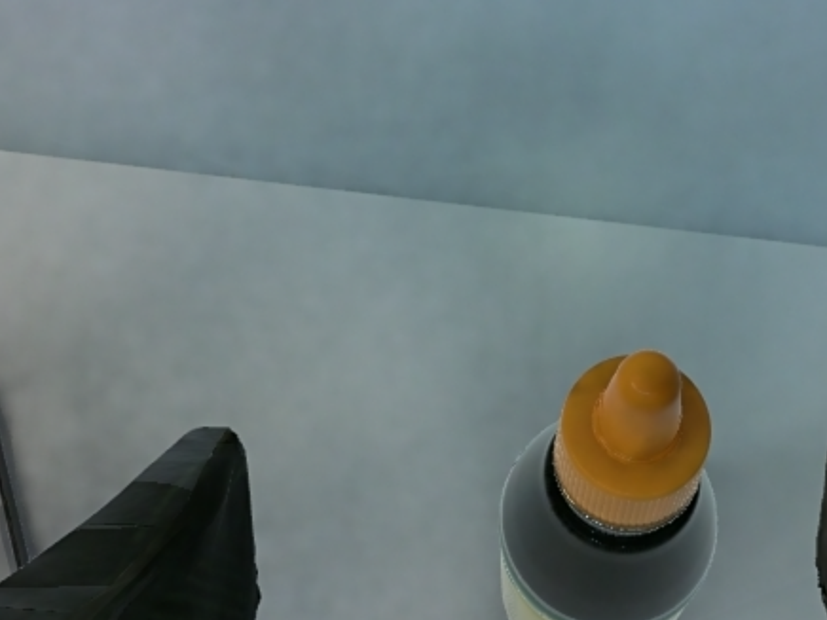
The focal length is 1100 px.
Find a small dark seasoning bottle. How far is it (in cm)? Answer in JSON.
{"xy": [558, 594], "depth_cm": 25.7}
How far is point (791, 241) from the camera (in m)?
0.42
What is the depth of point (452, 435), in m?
0.37
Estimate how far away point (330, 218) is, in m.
0.41
